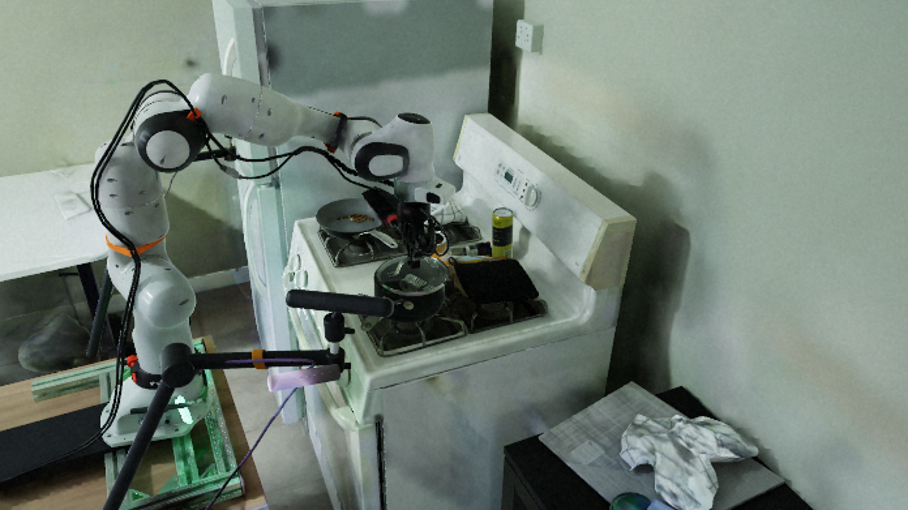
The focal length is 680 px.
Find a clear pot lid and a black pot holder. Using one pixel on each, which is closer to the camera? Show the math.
Clear pot lid: at (412, 286), depth: about 150.1 cm
Black pot holder: at (492, 287), depth: about 165.2 cm
Depths: 150.1 < 165.2
Closer to the camera: clear pot lid
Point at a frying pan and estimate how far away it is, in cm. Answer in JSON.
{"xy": [341, 209], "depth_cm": 199.2}
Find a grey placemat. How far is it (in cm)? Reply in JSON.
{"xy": [582, 437], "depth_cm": 151.4}
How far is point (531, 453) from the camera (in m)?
1.483
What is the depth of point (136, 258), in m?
1.256
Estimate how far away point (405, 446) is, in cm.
155.8
